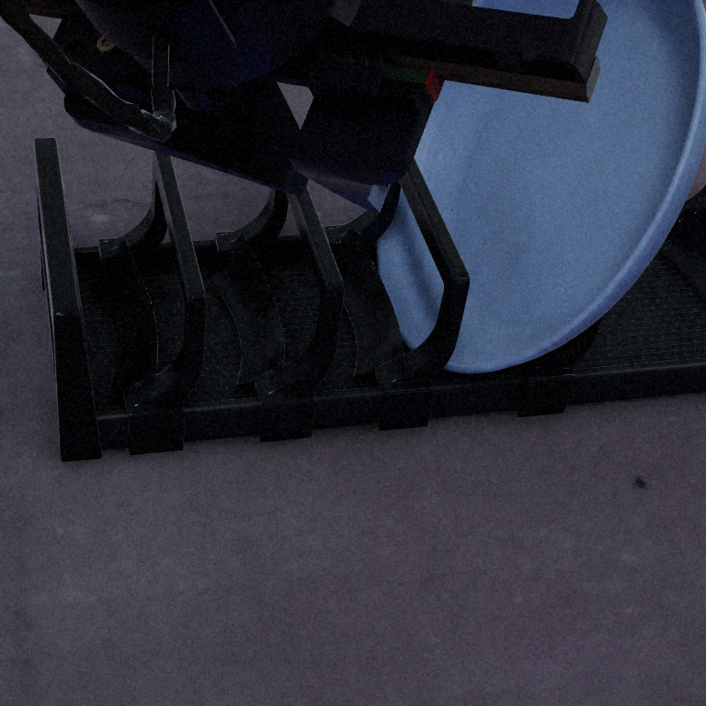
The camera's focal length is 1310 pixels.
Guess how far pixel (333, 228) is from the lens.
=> about 0.615 m
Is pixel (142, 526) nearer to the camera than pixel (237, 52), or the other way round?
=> pixel (237, 52)
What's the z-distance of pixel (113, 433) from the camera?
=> about 0.519 m
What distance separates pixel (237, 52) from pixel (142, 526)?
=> about 0.257 m
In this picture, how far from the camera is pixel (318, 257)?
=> about 0.512 m
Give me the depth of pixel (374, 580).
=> about 0.494 m
